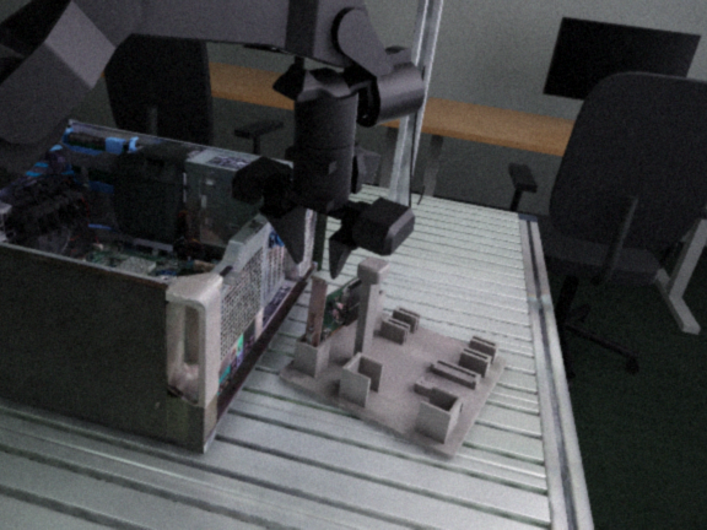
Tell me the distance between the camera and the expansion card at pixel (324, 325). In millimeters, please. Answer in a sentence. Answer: The range from the camera to the expansion card at pixel (324, 325) is 694mm.
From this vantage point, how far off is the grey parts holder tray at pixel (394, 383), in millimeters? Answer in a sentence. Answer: The grey parts holder tray at pixel (394, 383) sits 673mm from the camera.
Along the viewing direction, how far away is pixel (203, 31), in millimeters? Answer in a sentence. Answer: Measured from the camera, pixel (203, 31) is 391mm away.
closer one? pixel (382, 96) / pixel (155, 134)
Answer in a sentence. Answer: Of pixel (382, 96) and pixel (155, 134), nearest the camera position is pixel (382, 96).
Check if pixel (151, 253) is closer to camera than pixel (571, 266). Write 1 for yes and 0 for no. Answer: 1
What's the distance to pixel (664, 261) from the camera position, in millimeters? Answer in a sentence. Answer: Pixel (664, 261) lies at roughly 2130mm from the camera.
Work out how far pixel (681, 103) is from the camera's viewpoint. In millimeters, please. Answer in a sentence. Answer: The distance between the lens and pixel (681, 103) is 1643mm.
